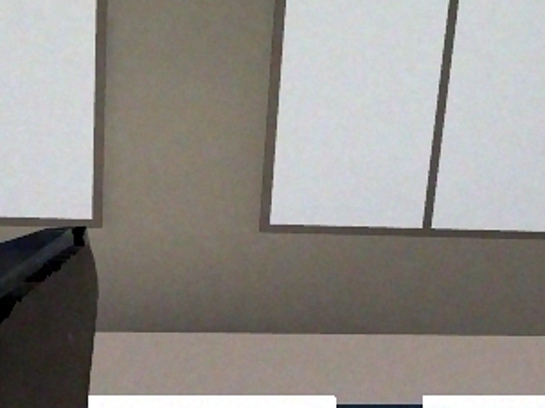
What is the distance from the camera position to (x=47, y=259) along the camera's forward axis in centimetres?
9.8

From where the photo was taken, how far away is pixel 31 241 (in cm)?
10.1

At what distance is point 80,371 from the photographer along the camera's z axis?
0.101 m

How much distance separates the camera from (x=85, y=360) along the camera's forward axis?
0.337 feet

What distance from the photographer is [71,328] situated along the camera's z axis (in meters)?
0.098

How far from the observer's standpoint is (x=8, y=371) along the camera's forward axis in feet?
0.263

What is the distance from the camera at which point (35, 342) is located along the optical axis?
8.7cm

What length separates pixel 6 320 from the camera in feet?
0.264
